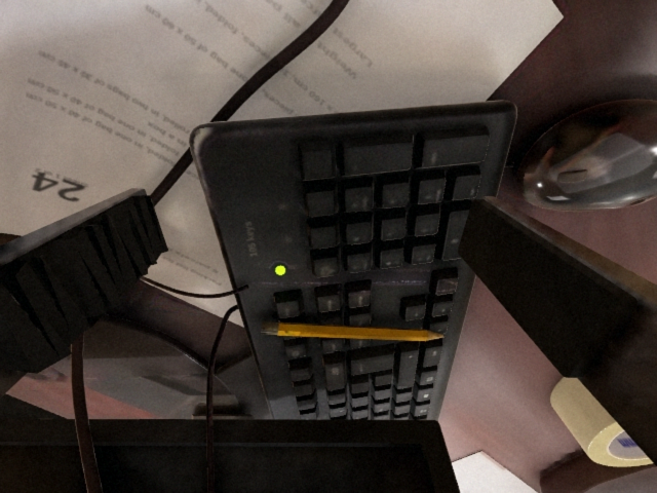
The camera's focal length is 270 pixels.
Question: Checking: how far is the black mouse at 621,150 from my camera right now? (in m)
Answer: 0.137 m from the camera.

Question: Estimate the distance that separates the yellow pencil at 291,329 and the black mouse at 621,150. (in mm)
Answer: Roughly 199 mm in a straight line.

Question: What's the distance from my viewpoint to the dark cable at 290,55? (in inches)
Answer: Estimated at 5.1 in.

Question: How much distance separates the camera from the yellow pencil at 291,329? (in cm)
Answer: Close to 16.3 cm.

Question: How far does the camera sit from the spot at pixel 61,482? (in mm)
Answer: 166 mm from the camera.

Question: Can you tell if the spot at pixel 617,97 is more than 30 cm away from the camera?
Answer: No

